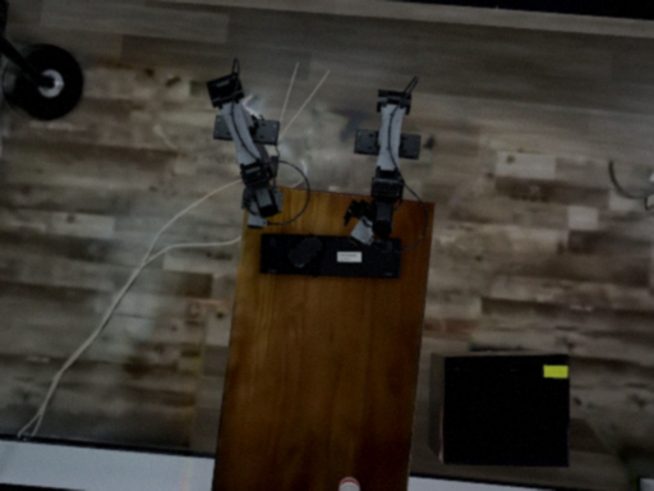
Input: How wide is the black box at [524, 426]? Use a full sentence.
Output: The width of the black box at [524, 426] is about 0.38 metres.
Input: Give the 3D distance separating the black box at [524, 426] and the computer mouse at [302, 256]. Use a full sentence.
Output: The direct distance between the black box at [524, 426] and the computer mouse at [302, 256] works out to 0.97 metres.
